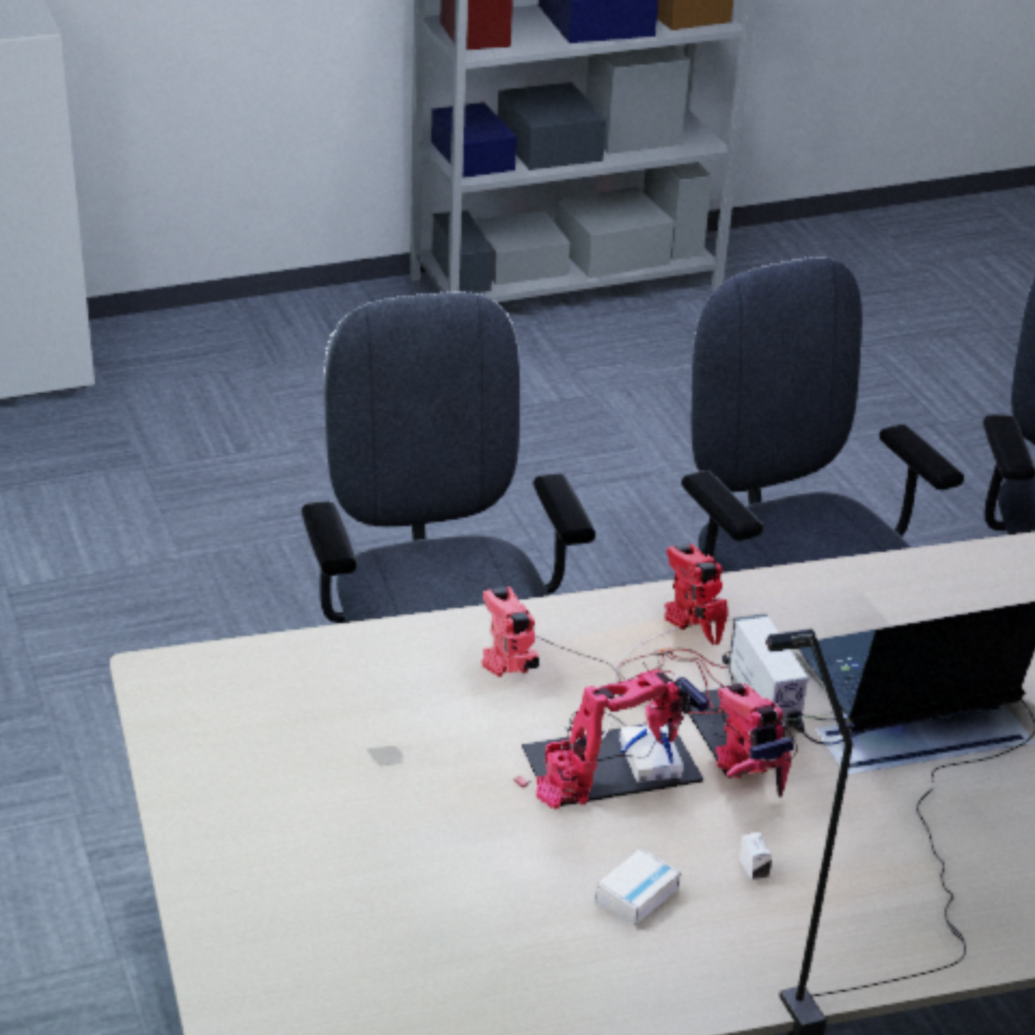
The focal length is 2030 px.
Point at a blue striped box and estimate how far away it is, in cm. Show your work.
Pixel: (635, 900)
Edges: (609, 909), (665, 862)
Size in pixels = sqrt((665 - 609)^2 + (909 - 862)^2) = 73 px
Physical size: about 14.3 cm
Distance from the camera = focal length * physical size / size in pixels = 2030 * 14.3 / 73 = 397.7 cm
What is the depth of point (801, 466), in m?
5.218
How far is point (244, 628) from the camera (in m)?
5.628
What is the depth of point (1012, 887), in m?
3.808
